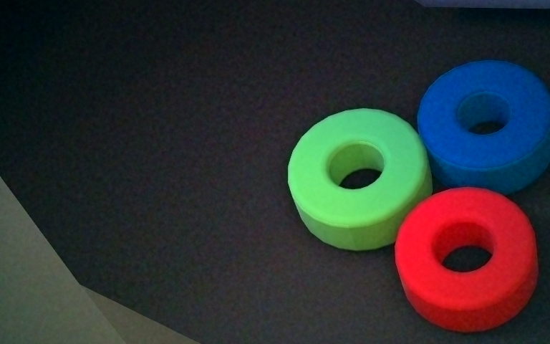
Please tell me the depth of the green toy ring at pixel (360, 210) as seen from the camera. (in m) Digits only. -> 0.294
What is the depth value of the surface at (441, 79) in m? Digits only. -> 0.310
How far apart are the surface at (396, 168) and the green toy ring at pixel (360, 210) in real space, point to point in m? Digits only. -> 0.015
Range to the red ring-shaped toy at pixel (453, 209) in m? Digits only. -> 0.287
What's the distance to the surface at (354, 113) from the camera position in m? Digits only. -> 0.311
